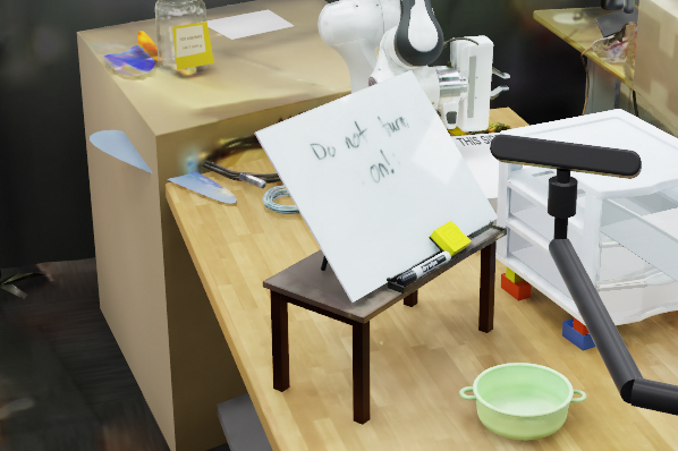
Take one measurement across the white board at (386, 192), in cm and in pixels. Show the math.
Actual span ~ 33.3 cm
Edge pixels: (340, 98), (429, 279)
Apparent span = sqrt((429 - 340)**2 + (279 - 98)**2) = 202 px
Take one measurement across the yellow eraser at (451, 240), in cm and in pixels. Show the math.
Actual span ~ 5.5 cm
Edge pixels: (438, 227), (461, 251)
Apparent span = sqrt((461 - 438)**2 + (251 - 227)**2) = 33 px
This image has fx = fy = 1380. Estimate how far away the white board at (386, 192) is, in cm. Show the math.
Distance = focal length * actual span / apparent span = 1380 * 33.3 / 202 = 227.5 cm
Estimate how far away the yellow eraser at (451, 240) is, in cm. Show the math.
Distance = focal length * actual span / apparent span = 1380 * 5.5 / 33 = 230.0 cm
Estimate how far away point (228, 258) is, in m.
2.69
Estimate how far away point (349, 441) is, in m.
2.11
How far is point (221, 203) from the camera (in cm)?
293.8
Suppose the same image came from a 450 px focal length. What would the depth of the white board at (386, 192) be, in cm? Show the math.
Distance = focal length * actual span / apparent span = 450 * 33.3 / 202 = 74.2 cm
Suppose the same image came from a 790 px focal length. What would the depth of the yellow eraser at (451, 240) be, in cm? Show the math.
Distance = focal length * actual span / apparent span = 790 * 5.5 / 33 = 131.7 cm
